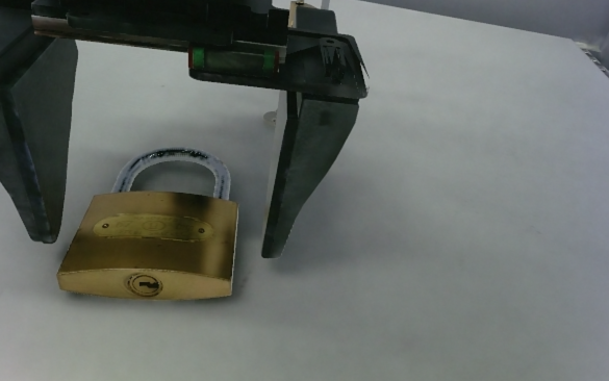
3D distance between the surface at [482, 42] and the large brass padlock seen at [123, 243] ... 19 in.
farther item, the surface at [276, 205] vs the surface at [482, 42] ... The surface at [482, 42].
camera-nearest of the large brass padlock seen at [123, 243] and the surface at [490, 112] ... The large brass padlock seen at [123, 243].
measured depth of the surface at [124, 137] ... 12 in.
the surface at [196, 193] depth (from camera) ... 10 in.
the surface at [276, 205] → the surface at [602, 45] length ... 26 in.
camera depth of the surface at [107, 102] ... 13 in.
